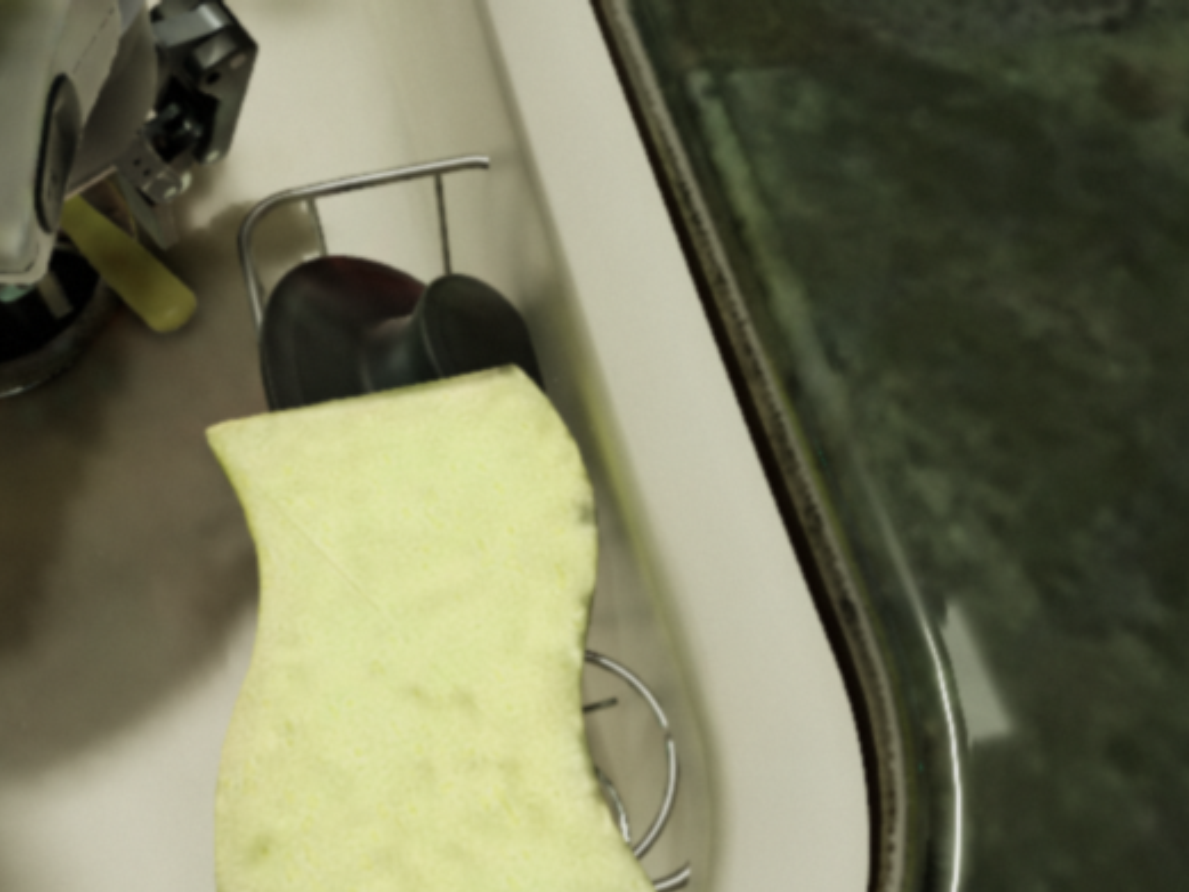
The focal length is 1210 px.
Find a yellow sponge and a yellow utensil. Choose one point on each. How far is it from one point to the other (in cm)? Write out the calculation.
Yellow sponge: at (389, 560), depth ≈ 23.9 cm
Yellow utensil: at (92, 229), depth ≈ 46.5 cm
Offset across the image ≈ 19.4 cm
Depth offset = 46.5 - 23.9 = 22.6 cm
Distance = √(offset across the image² + depth offset²) = √(19.4² + 22.6²) = 29.8 cm
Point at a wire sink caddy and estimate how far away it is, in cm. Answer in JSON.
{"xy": [350, 183], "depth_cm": 29.7}
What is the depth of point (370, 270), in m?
0.313
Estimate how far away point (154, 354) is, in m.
0.453
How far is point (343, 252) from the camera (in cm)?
46.4
